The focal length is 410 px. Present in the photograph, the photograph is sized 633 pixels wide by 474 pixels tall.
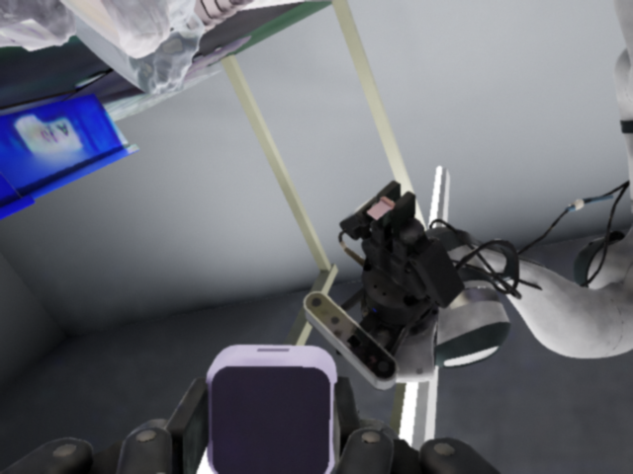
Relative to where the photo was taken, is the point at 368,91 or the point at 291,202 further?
the point at 291,202

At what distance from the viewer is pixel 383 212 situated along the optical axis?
0.30 m

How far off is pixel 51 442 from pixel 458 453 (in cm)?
10.4

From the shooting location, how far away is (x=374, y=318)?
0.44 meters

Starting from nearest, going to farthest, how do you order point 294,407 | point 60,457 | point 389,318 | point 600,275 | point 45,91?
point 60,457 < point 294,407 < point 389,318 < point 600,275 < point 45,91

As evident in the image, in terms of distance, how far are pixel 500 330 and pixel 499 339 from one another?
0.037ft

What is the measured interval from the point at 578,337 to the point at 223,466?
2.005 ft

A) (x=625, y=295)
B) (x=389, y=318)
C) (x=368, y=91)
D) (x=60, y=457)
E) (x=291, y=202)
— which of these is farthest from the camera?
(x=291, y=202)

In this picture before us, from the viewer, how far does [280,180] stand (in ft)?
5.45

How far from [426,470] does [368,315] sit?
346 millimetres

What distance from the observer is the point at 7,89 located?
2.141ft

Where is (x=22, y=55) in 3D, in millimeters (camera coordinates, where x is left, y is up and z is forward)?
(379, 234, 532)

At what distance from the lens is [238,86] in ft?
5.00

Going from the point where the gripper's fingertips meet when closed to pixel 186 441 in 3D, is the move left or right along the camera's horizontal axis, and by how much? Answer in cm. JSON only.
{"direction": "left", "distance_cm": 2.2}

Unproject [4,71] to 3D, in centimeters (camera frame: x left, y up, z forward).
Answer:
(42.4, 22.5, 56.2)

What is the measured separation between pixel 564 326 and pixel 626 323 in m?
0.10

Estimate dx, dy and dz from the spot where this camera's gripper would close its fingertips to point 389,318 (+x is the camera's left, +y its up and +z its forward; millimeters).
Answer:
(-91, -22, 267)

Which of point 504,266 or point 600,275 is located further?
point 600,275

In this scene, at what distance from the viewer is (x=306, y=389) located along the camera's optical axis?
0.15 metres

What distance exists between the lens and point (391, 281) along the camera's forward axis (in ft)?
1.34

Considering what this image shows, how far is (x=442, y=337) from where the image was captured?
0.50 metres

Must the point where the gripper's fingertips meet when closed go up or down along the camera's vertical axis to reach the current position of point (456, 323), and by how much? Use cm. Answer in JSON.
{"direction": "down", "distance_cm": 4.2}

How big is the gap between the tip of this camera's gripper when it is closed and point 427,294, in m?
0.23

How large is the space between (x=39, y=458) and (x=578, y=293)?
68.2 centimetres

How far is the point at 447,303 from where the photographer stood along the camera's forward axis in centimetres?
34.6

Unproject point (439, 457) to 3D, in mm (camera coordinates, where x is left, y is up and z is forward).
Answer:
(-30, -55, 102)

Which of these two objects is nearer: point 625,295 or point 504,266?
point 504,266
